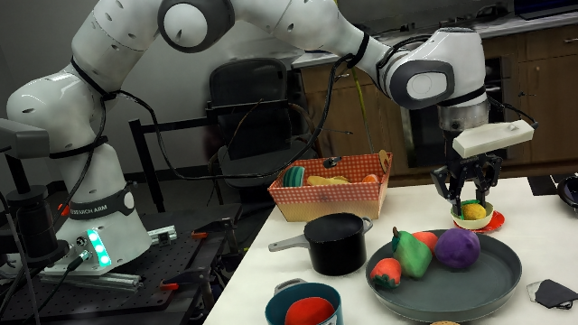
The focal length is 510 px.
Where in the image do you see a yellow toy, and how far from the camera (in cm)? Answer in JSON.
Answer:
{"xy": [470, 211], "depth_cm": 97.7}

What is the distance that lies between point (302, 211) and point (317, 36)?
1.516 ft

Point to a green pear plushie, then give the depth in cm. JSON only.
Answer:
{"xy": [411, 256], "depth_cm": 86.2}

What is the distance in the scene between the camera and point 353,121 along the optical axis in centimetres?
295.2

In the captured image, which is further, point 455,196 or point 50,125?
point 455,196

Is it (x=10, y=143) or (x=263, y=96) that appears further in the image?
(x=263, y=96)

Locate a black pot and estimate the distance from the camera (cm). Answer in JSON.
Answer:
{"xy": [336, 256], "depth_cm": 92.3}

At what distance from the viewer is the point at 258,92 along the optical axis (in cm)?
269.5

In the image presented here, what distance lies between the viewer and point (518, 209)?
104.9 cm

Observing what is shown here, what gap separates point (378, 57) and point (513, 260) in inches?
17.10

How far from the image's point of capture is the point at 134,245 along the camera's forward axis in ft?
3.412

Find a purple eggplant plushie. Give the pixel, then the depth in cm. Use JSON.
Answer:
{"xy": [456, 250], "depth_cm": 85.2}

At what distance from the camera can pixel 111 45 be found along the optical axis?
867mm

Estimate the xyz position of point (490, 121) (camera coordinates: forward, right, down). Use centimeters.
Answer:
(273.8, 108.7, -22.1)

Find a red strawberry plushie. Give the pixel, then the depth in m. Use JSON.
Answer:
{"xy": [391, 266], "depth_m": 0.848}

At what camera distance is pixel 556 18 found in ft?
8.176

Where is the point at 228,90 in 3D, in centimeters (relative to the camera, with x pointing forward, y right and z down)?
(269.4, -32.3, -38.0)

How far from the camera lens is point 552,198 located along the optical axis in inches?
42.01

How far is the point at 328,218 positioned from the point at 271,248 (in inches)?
5.56

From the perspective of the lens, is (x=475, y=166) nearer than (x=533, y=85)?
Yes

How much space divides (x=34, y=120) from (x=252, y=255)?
49.9 centimetres

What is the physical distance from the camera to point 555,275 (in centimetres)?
82.5
